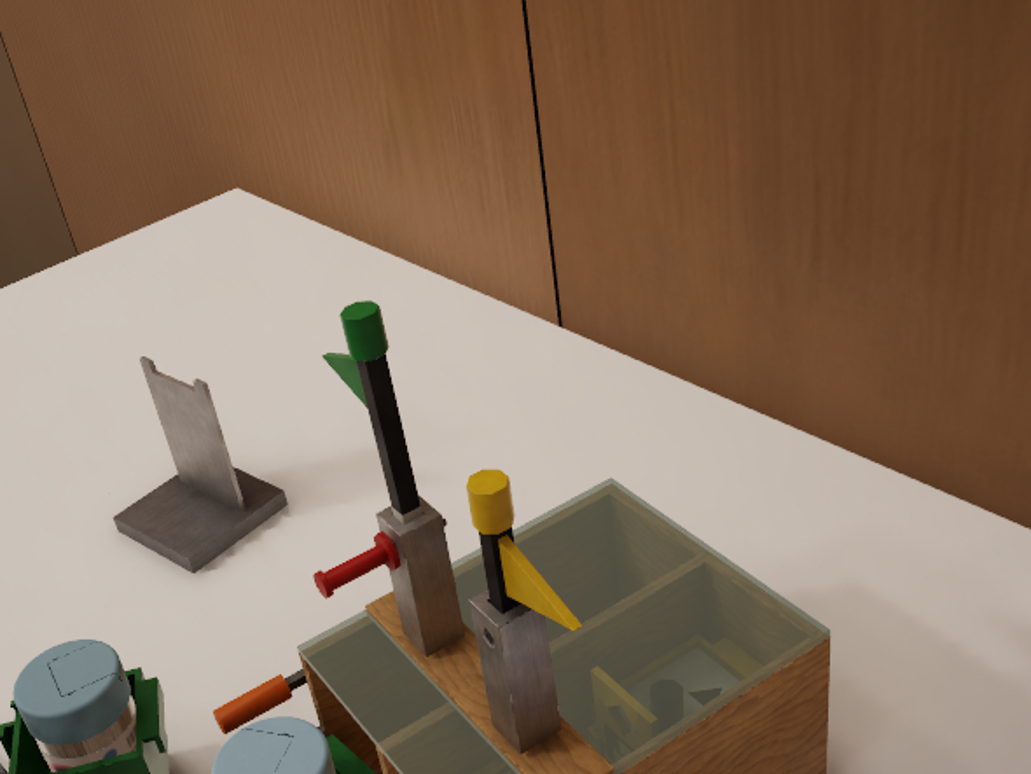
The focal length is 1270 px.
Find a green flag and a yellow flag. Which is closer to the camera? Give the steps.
Green flag: pixel (367, 385), depth ≈ 47.9 cm
Yellow flag: pixel (495, 505), depth ≈ 42.9 cm
Compare the depths: 42.9 < 47.9
Closer: yellow flag
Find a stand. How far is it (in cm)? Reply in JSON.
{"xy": [196, 505], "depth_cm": 81.8}
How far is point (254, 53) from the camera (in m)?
1.13
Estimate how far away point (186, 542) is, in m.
0.79
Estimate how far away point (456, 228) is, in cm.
101.3
